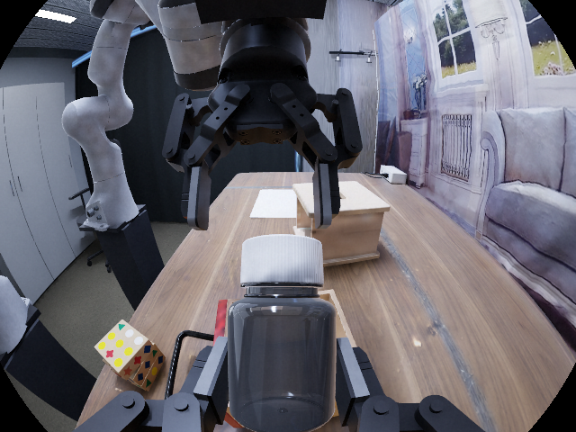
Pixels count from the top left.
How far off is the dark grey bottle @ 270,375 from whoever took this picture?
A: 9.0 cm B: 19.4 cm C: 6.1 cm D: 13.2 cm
C
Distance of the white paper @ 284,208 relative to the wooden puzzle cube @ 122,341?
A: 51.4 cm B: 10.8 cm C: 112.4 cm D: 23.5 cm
A
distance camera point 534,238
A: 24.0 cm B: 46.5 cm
A
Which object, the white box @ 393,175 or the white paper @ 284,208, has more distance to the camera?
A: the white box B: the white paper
A
